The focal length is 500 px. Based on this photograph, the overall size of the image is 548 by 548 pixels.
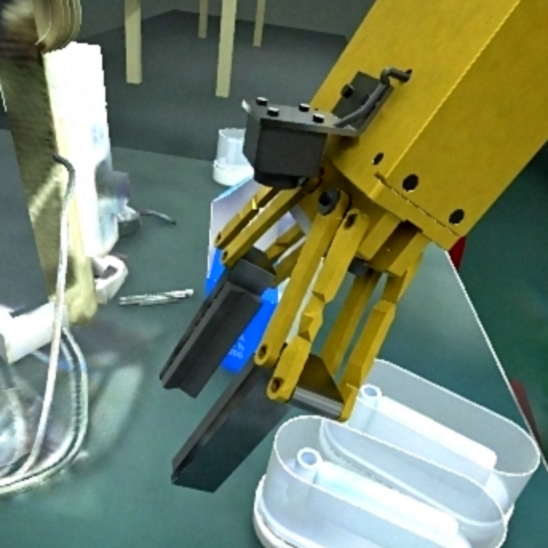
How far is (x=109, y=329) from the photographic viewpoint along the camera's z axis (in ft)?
1.972

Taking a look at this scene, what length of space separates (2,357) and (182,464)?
417 mm

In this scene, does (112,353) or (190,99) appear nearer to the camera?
(112,353)

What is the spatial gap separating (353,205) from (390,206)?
0.021m

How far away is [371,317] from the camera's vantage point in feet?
0.597

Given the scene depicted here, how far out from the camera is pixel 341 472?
1.202 feet

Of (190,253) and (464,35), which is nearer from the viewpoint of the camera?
(464,35)

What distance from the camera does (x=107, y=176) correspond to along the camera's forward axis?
0.532 m

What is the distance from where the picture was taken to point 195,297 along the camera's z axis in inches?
27.07

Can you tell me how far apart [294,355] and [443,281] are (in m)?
0.719

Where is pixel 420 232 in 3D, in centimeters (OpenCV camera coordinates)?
(4.8, -1.3, 16.9)

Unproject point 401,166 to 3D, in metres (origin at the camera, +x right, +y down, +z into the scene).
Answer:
(0.038, -0.031, 0.155)

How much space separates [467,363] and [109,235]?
1.538ft

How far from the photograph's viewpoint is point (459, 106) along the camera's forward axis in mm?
150

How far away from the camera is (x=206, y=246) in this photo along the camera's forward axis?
2.688 ft

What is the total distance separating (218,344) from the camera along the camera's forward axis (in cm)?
25.5

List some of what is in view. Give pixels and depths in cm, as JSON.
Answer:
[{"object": "translucent bag", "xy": [5, 420], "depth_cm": 45.4}, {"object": "translucent white container", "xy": [374, 529], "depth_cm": 32.9}, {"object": "white slab", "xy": [95, 235], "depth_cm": 53.8}]
